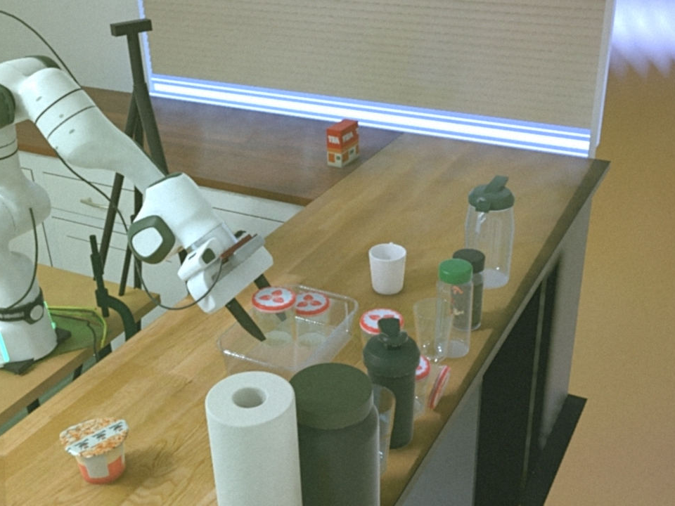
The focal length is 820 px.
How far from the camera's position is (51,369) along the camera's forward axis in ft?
6.104

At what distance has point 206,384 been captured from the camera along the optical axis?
153.3cm

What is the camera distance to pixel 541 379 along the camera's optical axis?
7.824 feet

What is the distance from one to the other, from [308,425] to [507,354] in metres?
0.925

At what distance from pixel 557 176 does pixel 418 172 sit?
1.339 feet

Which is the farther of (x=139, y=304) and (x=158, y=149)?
(x=139, y=304)

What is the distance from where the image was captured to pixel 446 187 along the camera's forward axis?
91.74 inches

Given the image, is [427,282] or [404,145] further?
[404,145]

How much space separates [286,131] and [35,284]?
47.29 inches

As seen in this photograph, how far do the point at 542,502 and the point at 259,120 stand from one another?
5.217 feet

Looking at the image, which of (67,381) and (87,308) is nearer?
(87,308)

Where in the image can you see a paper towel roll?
(245, 477)

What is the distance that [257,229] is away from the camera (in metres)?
2.467

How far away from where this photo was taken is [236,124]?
2.888 metres

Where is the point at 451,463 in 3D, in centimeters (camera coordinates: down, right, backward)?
(47.1, 25.4, -182.3)

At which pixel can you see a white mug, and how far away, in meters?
(392, 277), 1.781 meters

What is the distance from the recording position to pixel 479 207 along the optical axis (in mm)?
1712

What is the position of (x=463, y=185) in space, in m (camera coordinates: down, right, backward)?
(-0.193, 0.360, -2.340)

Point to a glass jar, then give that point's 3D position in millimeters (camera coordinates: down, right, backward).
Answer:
(283, 337), at (156, -100, -1501)

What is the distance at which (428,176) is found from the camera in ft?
7.903
